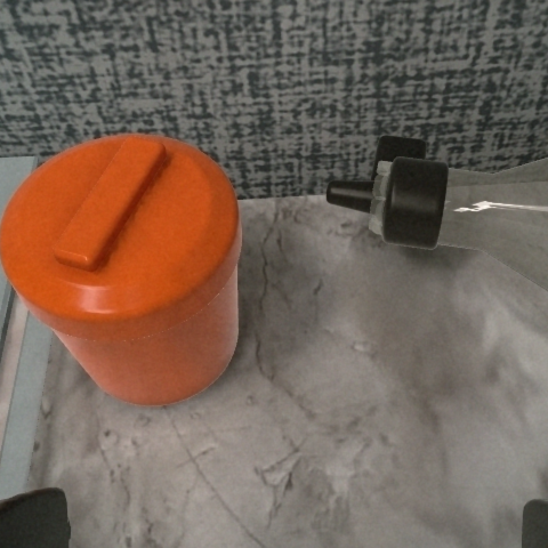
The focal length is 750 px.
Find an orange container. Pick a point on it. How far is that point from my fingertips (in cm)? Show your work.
Where the fingertips would meet: at (298, 487), depth: about 13.6 cm
Orange container: at (158, 300), depth: about 18.8 cm
Forward = object depth - fingertip depth = 18.8 - 13.6 = 5.2 cm
Right of the fingertips: about -3.7 cm
Down from the fingertips: about -3.2 cm
Total distance = sqrt(forward^2 + right^2 + down^2) = sqrt(5.2^2 + (-3.7)^2 + (-3.2)^2) = 7.1 cm
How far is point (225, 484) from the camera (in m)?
0.23
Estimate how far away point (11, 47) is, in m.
0.27
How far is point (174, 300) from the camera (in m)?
0.19
